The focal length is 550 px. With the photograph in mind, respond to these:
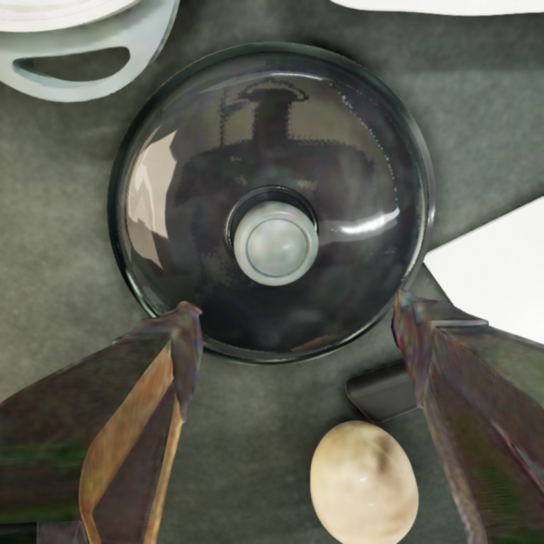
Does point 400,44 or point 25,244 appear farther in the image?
point 25,244

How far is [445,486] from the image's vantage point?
0.856ft

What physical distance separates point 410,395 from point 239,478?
9.2 centimetres

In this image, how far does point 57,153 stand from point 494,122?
0.153m

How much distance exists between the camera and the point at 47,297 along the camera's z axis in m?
0.215

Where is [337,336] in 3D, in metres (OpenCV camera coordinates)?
(0.025, 0.025, 0.210)

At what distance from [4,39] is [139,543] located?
0.117 meters

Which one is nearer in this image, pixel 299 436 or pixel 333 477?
pixel 333 477

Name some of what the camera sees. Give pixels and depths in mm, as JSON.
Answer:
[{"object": "black round lid", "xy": [264, 189], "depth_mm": 180}, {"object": "potato", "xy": [364, 477], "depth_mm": 204}]

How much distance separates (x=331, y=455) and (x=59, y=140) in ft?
0.501

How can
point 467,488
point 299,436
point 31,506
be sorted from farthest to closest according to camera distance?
point 299,436 > point 467,488 > point 31,506

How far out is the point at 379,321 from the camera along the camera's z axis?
0.213m

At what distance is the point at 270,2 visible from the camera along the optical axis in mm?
174

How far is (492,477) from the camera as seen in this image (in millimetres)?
109

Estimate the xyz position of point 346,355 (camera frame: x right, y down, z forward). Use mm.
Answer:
(31, 35, 229)

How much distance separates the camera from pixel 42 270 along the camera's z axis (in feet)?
0.688

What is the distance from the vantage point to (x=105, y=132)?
18.9 cm

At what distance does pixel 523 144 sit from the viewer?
0.638ft
